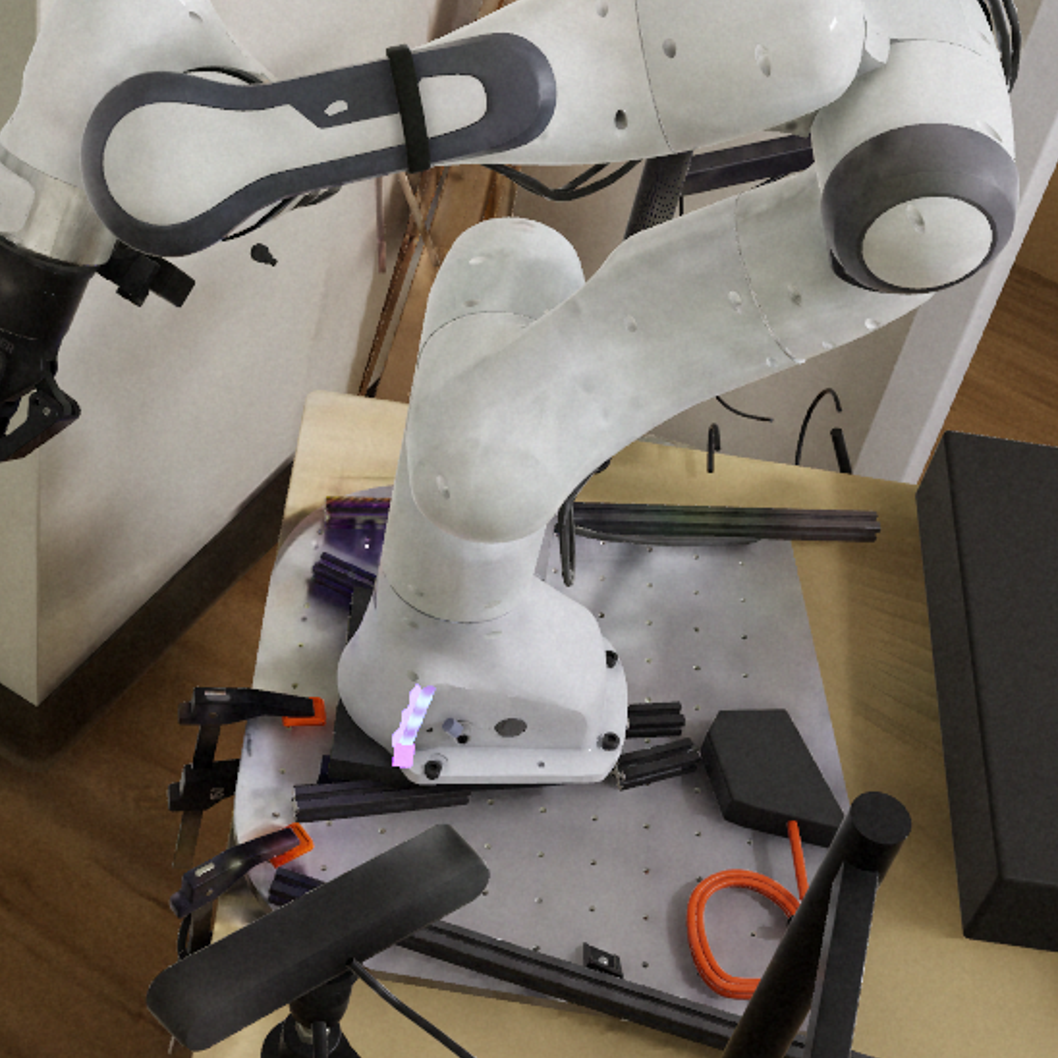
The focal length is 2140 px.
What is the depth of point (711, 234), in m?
1.29
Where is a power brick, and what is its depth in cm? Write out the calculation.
Pixel: (765, 779)
Edges: (720, 808), (812, 757)
Span in pixels = √((812 - 720)² + (808 - 757)²) = 105 px
Physical span ≈ 8.3 cm
Distance from the camera = focal length × physical span / span in pixels = 2140 × 8.3 / 105 = 169.2 cm
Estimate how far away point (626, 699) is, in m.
1.65
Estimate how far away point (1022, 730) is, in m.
1.64
